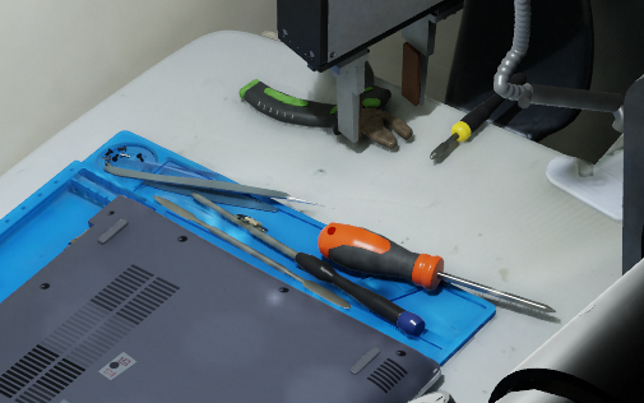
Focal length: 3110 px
In this picture, how far from the camera is point <367, 327>?
Answer:
6.2 ft.
How far is the white bracket at pixel <563, 172> away from point <342, 27>?
Answer:
0.6 ft.
If I'm looking through this camera, how far away is the white bracket at pixel <563, 172>?
Answer:
6.6 ft.
What distance is point <18, 332> from the camera at?
Answer:
6.3 ft.
Please report the distance between the lens and point <531, 205>.
Answer:
6.6 ft.
How distant is point <531, 205> from point <444, 286>?
Answer:
0.3 ft.
